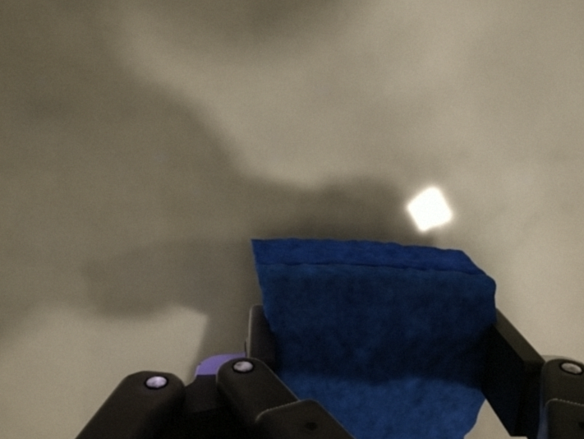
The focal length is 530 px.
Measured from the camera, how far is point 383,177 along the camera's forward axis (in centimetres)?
17.9

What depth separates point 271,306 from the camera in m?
0.138

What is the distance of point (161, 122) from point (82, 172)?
0.029 meters

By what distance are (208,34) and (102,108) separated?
3.9 cm

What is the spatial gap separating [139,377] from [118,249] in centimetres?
7.1

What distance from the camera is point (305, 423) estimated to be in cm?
9.0

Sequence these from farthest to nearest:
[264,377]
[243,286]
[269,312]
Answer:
[243,286] > [269,312] > [264,377]

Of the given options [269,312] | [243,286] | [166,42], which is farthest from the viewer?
[243,286]

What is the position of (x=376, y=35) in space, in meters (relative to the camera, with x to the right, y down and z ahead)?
(0.026, -0.056, 0.168)

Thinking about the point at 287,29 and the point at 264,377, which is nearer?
the point at 264,377

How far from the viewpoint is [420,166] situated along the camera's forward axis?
7.07 inches

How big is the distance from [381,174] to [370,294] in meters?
0.052

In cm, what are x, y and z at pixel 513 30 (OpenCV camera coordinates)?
(7.0, -6.0, 17.2)

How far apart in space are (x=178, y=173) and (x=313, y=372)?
0.248 feet

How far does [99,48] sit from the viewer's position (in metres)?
0.160

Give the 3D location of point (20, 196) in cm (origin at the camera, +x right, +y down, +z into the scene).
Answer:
(-8.4, -0.7, 16.7)

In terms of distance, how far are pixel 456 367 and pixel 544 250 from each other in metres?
0.069

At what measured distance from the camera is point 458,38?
0.171m

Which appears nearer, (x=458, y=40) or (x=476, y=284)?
(x=476, y=284)

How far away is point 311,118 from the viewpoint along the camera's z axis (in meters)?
0.172

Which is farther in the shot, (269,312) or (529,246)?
(529,246)

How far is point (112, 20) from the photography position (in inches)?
6.24

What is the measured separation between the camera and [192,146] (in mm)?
170
